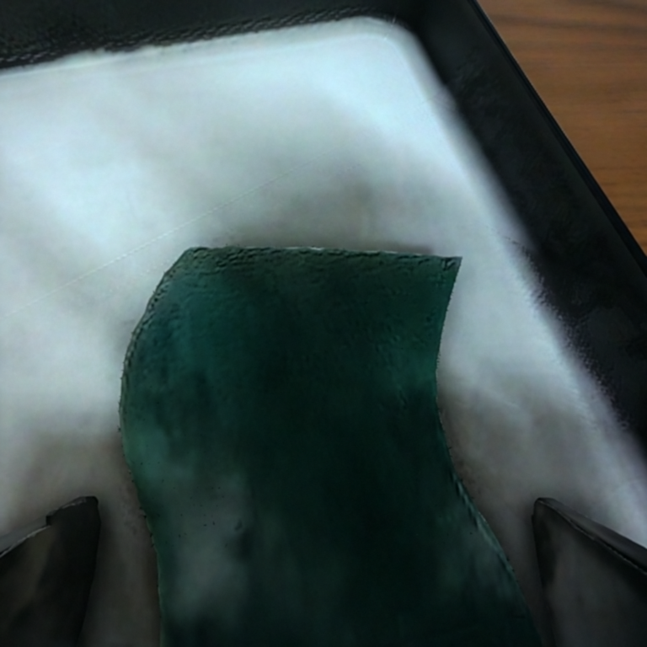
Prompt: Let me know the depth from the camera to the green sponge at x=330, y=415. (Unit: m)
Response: 0.082 metres

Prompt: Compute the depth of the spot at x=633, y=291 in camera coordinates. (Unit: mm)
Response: 90 millimetres

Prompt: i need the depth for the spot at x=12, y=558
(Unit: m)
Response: 0.063 metres

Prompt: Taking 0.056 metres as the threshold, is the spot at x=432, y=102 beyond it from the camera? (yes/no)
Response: Yes

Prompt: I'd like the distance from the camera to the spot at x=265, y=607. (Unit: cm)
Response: 6.9 centimetres

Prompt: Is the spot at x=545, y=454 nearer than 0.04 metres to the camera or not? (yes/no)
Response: No

